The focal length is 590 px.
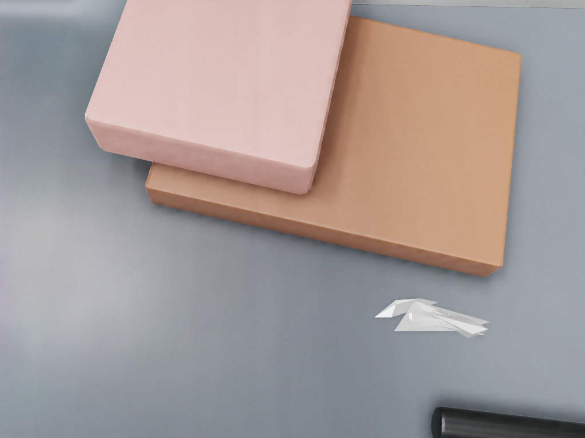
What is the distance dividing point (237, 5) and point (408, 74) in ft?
0.31

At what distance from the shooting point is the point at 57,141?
0.976ft

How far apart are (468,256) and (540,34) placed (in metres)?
0.16

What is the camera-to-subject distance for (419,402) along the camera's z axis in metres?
0.27

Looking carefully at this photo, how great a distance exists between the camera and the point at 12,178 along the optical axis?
28.9cm

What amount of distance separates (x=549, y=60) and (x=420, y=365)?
7.57 inches

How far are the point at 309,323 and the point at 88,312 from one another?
0.336 ft

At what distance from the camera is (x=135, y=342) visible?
0.27 meters

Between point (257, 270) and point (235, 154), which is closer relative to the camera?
point (235, 154)

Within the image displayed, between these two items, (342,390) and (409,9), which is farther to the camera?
(409,9)

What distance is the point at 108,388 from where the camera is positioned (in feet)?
0.86

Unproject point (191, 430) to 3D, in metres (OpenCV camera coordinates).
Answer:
(-0.044, 0.093, 0.259)

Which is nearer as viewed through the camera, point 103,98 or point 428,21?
point 103,98

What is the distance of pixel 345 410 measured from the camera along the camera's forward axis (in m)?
0.27

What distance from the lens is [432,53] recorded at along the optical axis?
1.002 ft

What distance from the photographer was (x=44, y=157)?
294mm

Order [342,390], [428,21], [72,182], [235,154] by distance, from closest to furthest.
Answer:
[235,154] < [342,390] < [72,182] < [428,21]

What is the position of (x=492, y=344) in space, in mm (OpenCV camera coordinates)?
(96, 60, 282)

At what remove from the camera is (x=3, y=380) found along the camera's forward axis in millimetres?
259

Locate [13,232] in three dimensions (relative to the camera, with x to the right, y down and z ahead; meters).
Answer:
(-0.133, 0.007, 0.281)

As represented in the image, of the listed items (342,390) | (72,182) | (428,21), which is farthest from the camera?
(428,21)

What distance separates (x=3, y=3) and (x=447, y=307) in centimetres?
28.5
